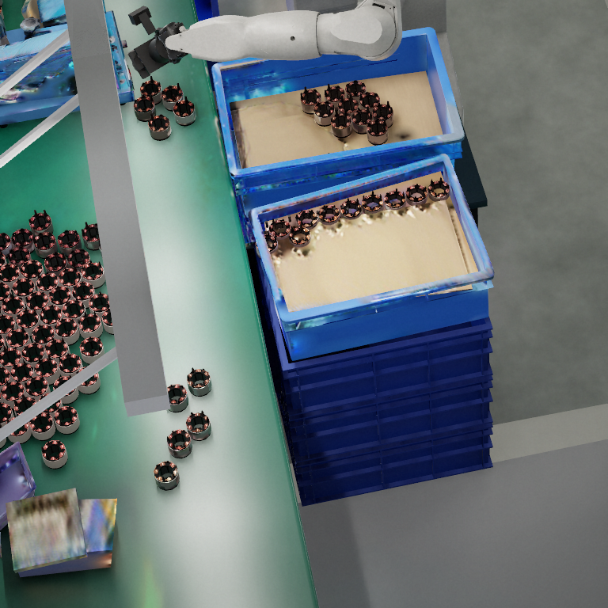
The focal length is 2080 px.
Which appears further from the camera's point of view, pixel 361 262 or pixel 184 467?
pixel 361 262

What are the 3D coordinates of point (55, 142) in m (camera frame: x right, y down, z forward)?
(-0.566, -0.368, 4.736)

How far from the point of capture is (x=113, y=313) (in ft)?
9.651

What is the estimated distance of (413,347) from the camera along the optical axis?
457.0cm

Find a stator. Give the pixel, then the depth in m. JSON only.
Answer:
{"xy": [161, 134], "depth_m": 4.694}

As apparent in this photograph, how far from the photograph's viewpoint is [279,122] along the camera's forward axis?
15.962 feet

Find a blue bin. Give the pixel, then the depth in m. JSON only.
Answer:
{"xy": [395, 305], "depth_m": 4.430}

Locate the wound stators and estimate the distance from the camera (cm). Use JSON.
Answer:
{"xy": [370, 113], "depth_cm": 479.0}

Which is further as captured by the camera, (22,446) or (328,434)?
(328,434)

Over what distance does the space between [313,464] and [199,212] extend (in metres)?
0.679

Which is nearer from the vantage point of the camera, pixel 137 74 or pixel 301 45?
pixel 301 45

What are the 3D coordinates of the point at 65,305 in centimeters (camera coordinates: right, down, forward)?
(-50.5, 0.3, 441.1)

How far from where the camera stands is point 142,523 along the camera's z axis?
4.115 meters

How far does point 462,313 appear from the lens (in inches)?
177.54

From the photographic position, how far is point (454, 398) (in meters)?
4.762

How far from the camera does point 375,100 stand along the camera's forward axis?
4.836 metres

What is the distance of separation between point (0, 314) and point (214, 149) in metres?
0.639

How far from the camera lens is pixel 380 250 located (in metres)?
4.504

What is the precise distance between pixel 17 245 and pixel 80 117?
1.342 feet

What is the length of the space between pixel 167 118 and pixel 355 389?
74.5cm
